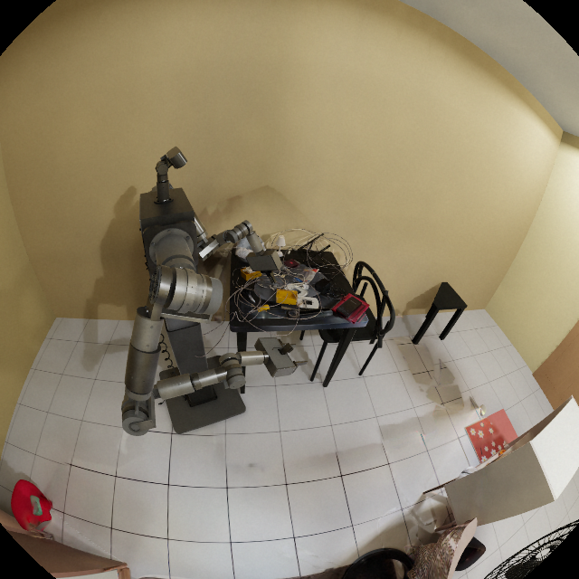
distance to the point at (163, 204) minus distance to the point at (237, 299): -49 centimetres.
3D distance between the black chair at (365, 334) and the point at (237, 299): 82 centimetres.
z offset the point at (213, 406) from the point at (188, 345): 34 centimetres.
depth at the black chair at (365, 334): 154 centimetres.
